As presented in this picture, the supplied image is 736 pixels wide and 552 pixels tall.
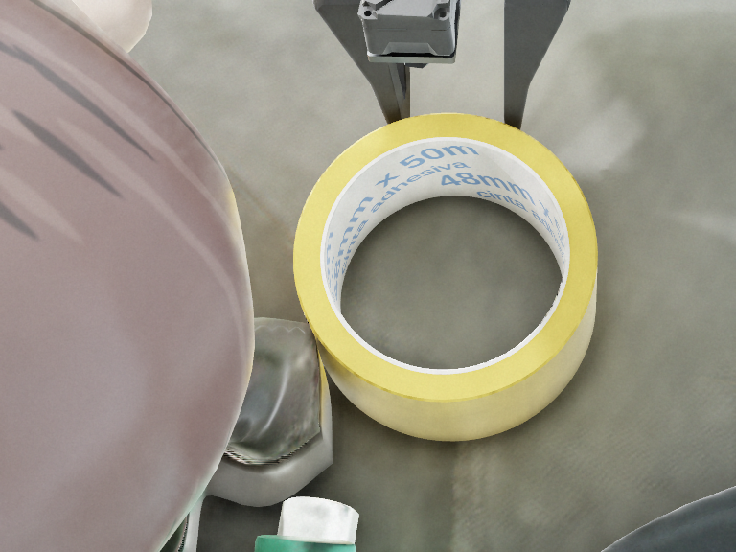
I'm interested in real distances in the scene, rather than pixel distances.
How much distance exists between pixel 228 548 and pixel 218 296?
305 mm

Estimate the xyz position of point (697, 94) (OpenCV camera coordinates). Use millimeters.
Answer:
(115, -64, 834)

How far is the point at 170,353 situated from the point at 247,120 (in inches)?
14.16

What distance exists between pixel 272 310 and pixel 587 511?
0.129 meters

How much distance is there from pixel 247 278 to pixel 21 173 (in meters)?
0.068

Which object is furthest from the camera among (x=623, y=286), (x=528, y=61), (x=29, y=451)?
(x=623, y=286)

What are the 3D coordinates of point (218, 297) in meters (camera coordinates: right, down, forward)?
(-0.032, 0.005, 0.510)

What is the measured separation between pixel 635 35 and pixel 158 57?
17.1cm

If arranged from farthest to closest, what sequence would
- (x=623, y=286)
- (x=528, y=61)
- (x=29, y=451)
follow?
(x=623, y=286) > (x=528, y=61) > (x=29, y=451)

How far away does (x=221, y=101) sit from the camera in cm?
85.0

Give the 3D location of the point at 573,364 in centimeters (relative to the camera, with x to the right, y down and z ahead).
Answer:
(6.8, 2.9, 79.2)

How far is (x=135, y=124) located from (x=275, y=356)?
265 mm

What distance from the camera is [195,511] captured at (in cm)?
77.0

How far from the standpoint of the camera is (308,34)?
0.856 metres

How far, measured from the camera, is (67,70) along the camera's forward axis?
0.505 metres

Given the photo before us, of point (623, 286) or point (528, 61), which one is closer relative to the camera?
point (528, 61)

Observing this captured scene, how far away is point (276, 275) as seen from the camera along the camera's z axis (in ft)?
2.713

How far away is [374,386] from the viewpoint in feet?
2.484

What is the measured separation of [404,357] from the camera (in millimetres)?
813

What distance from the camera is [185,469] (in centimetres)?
50.6

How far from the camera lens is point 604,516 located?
2.596 ft

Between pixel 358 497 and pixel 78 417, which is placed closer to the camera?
pixel 78 417

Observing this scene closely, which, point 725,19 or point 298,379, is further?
point 725,19
